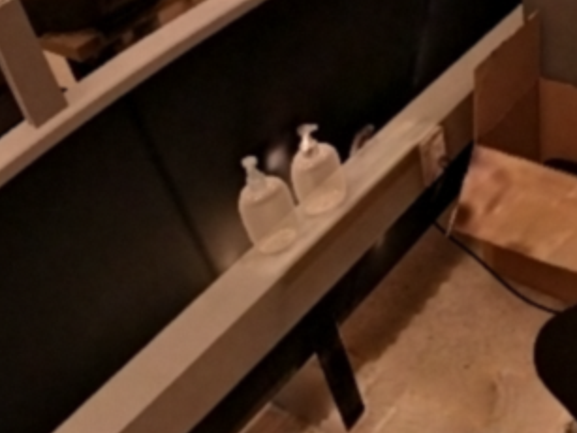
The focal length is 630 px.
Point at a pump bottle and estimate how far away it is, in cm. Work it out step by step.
Pixel: (324, 185)
Edge pixels: (291, 174), (340, 162)
Apparent size = √((340 − 291)² + (174 − 162)²) = 50 px
Real size ≈ 8.4 cm
Distance from the camera = focal length × real size / apparent size = 630 × 8.4 / 50 = 105.8 cm
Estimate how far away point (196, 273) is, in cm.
94.8
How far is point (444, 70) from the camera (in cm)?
128.8
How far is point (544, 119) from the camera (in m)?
1.373
